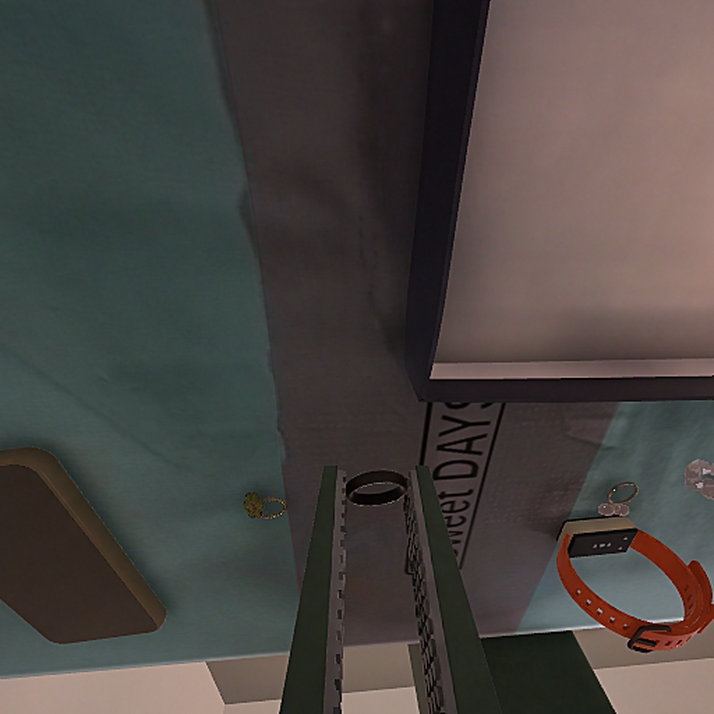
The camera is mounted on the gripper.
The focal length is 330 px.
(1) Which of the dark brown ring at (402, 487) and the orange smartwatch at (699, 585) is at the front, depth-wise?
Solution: The nearer to the camera, of the dark brown ring at (402, 487) and the orange smartwatch at (699, 585), is the dark brown ring.
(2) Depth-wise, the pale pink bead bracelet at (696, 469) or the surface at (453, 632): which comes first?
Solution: Between the surface at (453, 632) and the pale pink bead bracelet at (696, 469), the nearer to the camera turns out to be the surface at (453, 632).
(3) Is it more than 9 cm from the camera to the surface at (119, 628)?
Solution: yep
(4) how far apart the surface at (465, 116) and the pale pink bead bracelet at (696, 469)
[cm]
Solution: The straight-line distance between the surface at (465, 116) and the pale pink bead bracelet at (696, 469) is 23.5 cm.
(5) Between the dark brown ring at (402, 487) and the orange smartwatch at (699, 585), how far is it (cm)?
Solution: The actual distance between the orange smartwatch at (699, 585) and the dark brown ring at (402, 487) is close to 19.9 cm.
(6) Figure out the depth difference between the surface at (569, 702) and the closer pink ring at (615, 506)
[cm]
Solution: Relative to the camera, the surface at (569, 702) is deeper than the pink ring at (615, 506) by 7.1 cm.
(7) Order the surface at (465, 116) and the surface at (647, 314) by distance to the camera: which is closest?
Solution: Between the surface at (465, 116) and the surface at (647, 314), the lens is nearest to the surface at (465, 116).
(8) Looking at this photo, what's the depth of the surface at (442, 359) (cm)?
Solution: From where the picture was taken, the surface at (442, 359) is about 14.8 cm away.
